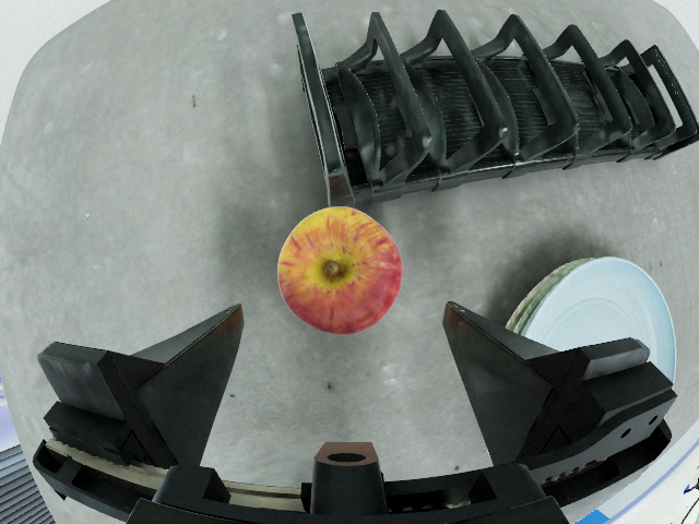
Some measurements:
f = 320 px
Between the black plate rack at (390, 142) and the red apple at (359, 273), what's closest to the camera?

red apple

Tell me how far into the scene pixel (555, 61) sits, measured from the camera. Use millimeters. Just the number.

218

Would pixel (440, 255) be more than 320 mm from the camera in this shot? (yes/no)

no

